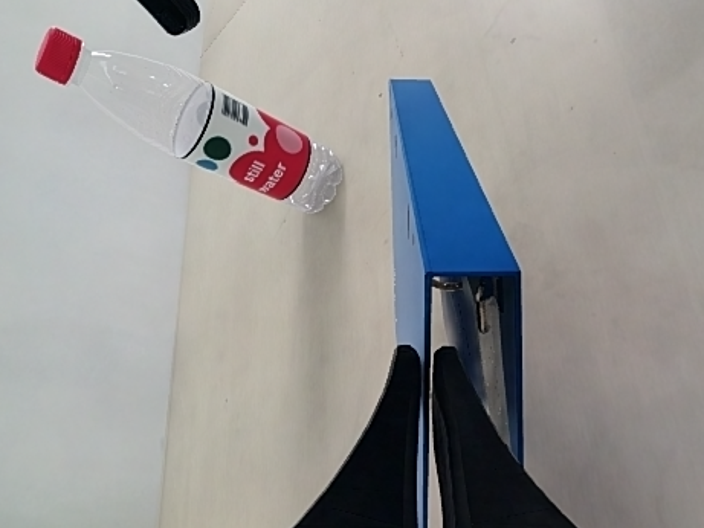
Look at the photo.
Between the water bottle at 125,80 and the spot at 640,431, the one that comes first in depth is the spot at 640,431.
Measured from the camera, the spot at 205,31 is 93 cm away.
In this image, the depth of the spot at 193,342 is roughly 65 cm.
